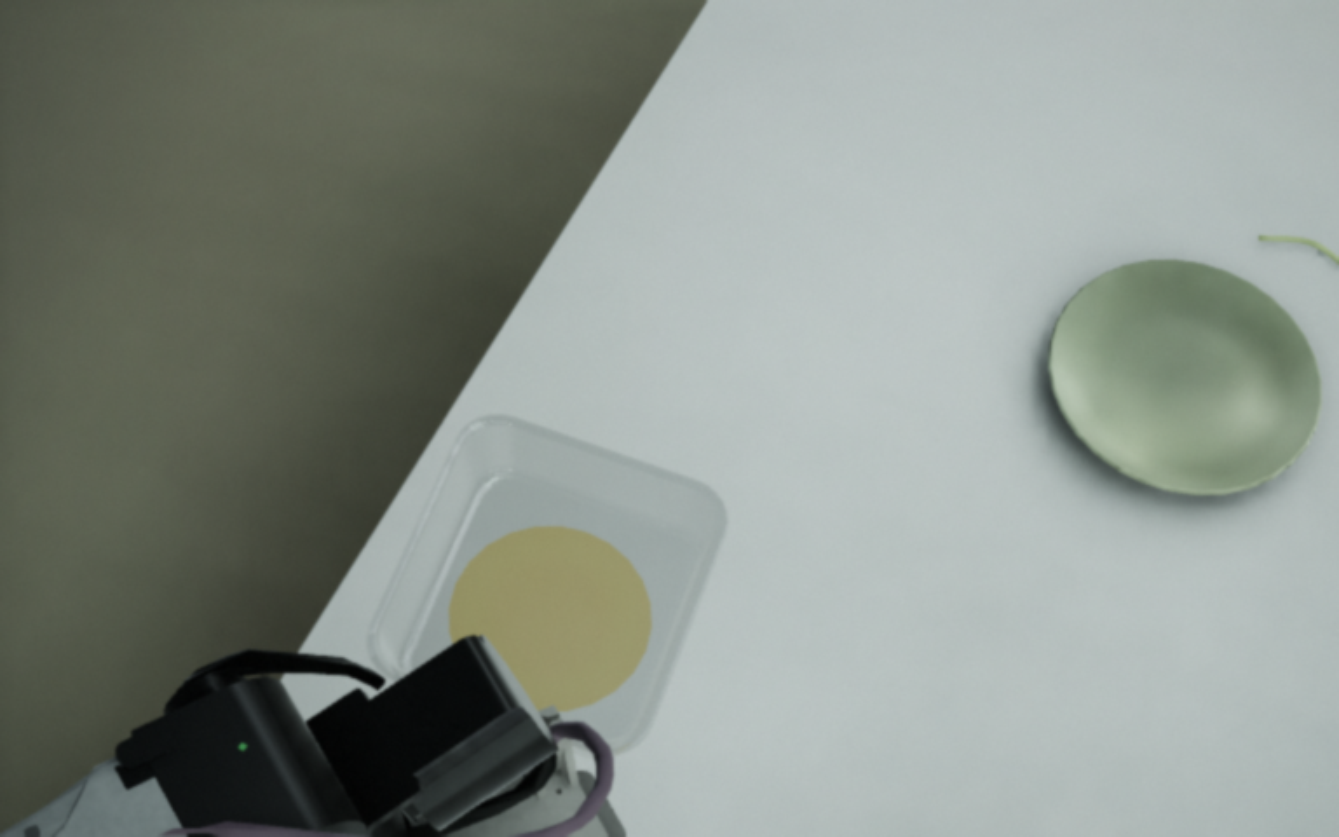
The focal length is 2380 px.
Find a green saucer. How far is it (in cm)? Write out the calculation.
Pixel: (1144, 333)
Edges: (1060, 314), (1310, 440)
Span in the image = √((1310 - 1060)² + (440 - 314)²) = 280 px
Physical span ≈ 16.7 cm
Depth = focal length × physical span / span in the image = 2380 × 16.7 / 280 = 141.9 cm
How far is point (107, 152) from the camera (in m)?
2.37
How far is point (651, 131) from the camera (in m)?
1.53
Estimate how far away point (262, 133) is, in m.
2.40
